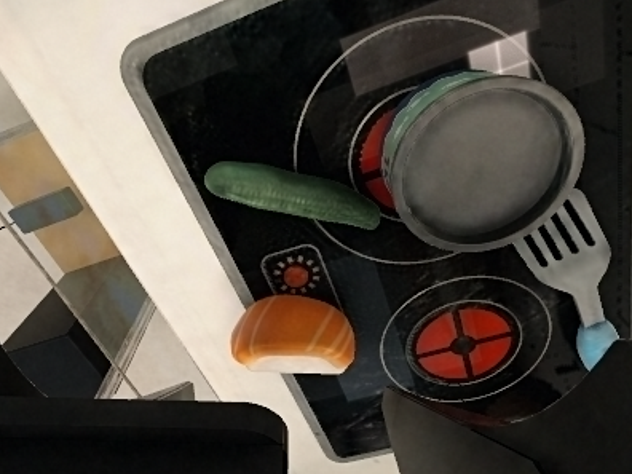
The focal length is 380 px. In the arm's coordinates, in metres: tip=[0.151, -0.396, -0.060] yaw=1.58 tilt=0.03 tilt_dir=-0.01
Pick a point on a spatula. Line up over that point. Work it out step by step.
Spatula: at (584, 265)
Going straight down, the gripper lands at: (288, 349)
Offset right in the image ≈ 0.129 m
Offset up in the image ≈ 0.037 m
Image right, in the arm's axes = (cos(yaw), sin(yaw)) = (cos(1.58), sin(1.58)) = (-0.009, 1.000)
Image up, in the arm's axes = (-sin(yaw), cos(yaw)) = (-1.000, -0.009)
Move = offset right × image right + offset up × image up = 0.129 × (-0.009, 1.000) + 0.037 × (-1.000, -0.009) = (-0.038, 0.129) m
Target = tip + move = (0.151, -0.396) + (-0.038, 0.129) = (0.113, -0.267) m
Distance to move = √((-0.038)² + 0.129²) = 0.134 m
Lined up before the move (within 0.02 m)? 0.134 ≥ 0.02, so no
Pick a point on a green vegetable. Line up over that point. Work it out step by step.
Green vegetable: at (222, 179)
Going straight down, the gripper lands at: (288, 349)
Offset right in the image ≈ -0.028 m
Offset up in the image ≈ 0.074 m
Image right, in the arm's axes = (cos(yaw), sin(yaw)) = (cos(1.58), sin(1.58)) = (-0.009, 1.000)
Image up, in the arm's axes = (-sin(yaw), cos(yaw)) = (-1.000, -0.009)
Move = offset right × image right + offset up × image up = -0.028 × (-0.009, 1.000) + 0.074 × (-1.000, -0.009) = (-0.074, -0.029) m
Target = tip + move = (0.151, -0.396) + (-0.074, -0.029) = (0.077, -0.425) m
Distance to move = √((-0.074)² + (-0.029)²) = 0.079 m
Lined up before the move (within 0.02 m)? 0.079 ≥ 0.02, so no
